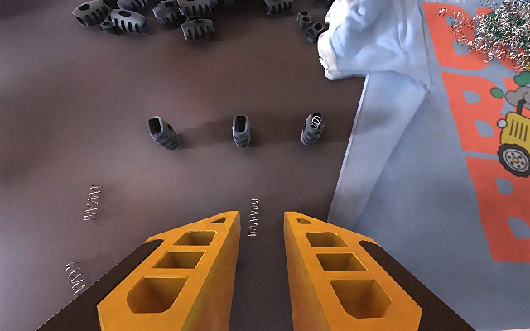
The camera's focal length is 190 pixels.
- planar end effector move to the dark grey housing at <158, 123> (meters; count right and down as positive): (-0.055, -0.037)
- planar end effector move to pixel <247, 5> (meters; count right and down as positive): (-0.012, -0.103)
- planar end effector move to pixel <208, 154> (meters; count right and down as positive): (-0.032, -0.017)
